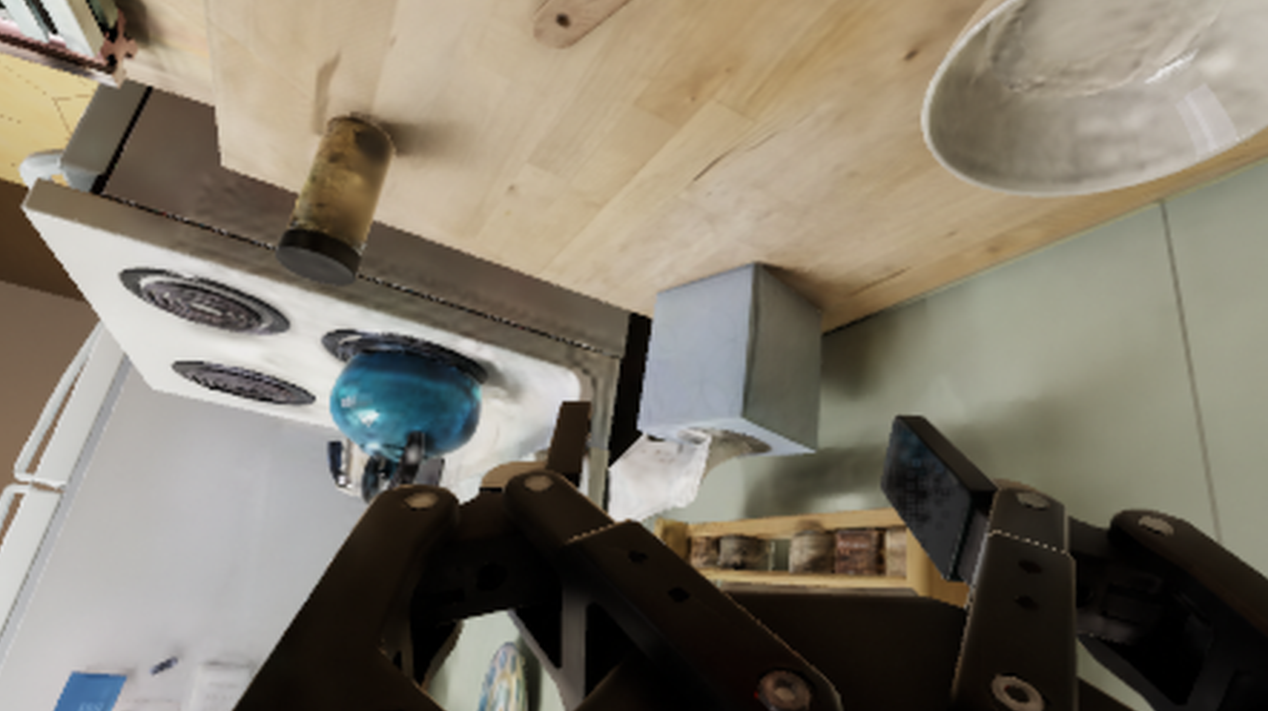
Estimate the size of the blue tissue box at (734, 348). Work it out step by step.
Real span ≈ 14.2 cm
Opposite edges: (727, 438), (742, 267)
Span in pixels = sqrt((742 - 727)^2 + (438 - 267)^2) = 172 px
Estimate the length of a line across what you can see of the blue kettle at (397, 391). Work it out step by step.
Real span ≈ 17.0 cm
Opposite edges: (366, 352), (447, 455)
Span in pixels = sqrt((447 - 366)^2 + (455 - 352)^2) = 131 px
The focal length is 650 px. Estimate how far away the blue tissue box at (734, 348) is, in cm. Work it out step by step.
Distance from the camera = focal length * real span / span in pixels = 650 * 14.2 / 172 = 53.7 cm
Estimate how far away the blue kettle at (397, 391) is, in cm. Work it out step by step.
Distance from the camera = focal length * real span / span in pixels = 650 * 17.0 / 131 = 84.4 cm
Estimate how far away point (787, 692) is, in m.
0.068
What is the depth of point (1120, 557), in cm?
11.3
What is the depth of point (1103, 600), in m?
0.115
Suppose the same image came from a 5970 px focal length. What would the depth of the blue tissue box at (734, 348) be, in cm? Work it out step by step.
Distance from the camera = focal length * real span / span in pixels = 5970 * 14.2 / 172 = 492.9 cm
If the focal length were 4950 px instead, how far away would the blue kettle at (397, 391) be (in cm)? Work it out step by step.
Distance from the camera = focal length * real span / span in pixels = 4950 * 17.0 / 131 = 642.4 cm
